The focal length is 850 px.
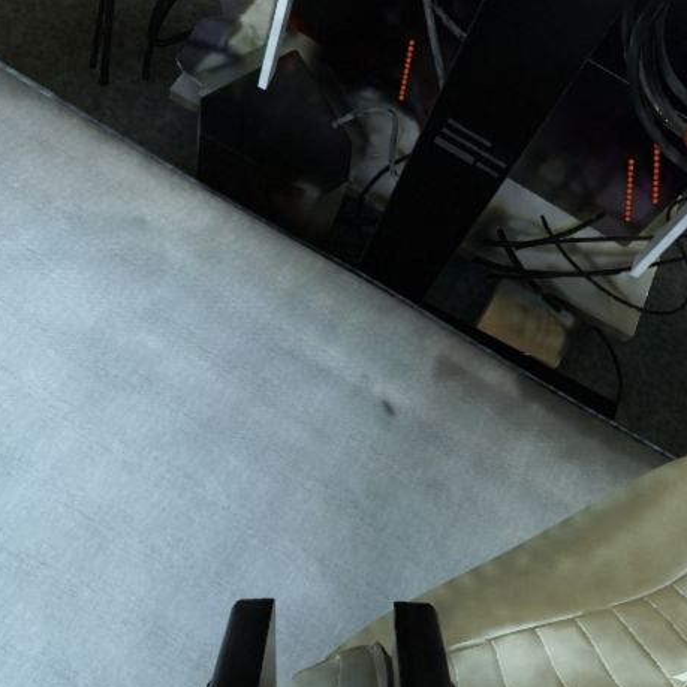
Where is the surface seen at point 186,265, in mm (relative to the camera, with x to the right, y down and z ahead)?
(-109, -54, 588)

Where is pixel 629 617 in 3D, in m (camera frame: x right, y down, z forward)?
(0.060, 0.057, 0.177)

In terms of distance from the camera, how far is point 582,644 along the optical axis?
168mm

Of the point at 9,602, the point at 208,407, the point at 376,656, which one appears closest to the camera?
the point at 376,656

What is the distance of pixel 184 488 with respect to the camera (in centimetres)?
52.7

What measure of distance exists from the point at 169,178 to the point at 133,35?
630 mm

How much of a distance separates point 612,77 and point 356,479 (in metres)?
0.535

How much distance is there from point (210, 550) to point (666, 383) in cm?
79.0

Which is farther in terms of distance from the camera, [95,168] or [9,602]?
[95,168]

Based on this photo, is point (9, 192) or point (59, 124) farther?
point (59, 124)

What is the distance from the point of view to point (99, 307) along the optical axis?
558 millimetres

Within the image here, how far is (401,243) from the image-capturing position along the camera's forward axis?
2.644ft

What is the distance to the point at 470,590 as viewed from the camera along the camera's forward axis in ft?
0.581

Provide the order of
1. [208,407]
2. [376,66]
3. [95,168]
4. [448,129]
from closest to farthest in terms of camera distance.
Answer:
[208,407] → [95,168] → [448,129] → [376,66]

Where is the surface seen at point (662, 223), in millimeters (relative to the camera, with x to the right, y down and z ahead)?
(405, -152, 1073)

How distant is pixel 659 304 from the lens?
1.163 meters

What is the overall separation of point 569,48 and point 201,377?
319 millimetres

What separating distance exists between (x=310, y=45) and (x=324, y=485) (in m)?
0.651

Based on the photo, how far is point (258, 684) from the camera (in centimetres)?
10.0

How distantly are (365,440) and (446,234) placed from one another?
0.876ft

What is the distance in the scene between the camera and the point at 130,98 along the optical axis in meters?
1.115

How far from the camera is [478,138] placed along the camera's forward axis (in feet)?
2.105

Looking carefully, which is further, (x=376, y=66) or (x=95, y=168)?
(x=376, y=66)
